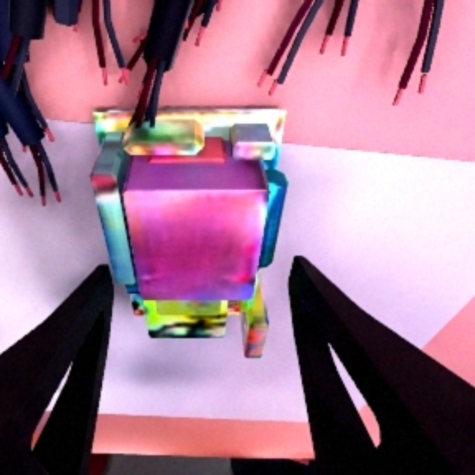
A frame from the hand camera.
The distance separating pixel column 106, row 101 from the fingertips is six centimetres.
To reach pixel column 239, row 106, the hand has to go right.
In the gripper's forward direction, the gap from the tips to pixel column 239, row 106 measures one centimetre.
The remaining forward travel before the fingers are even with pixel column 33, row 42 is one centimetre.
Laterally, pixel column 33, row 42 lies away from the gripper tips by four centimetres to the left.
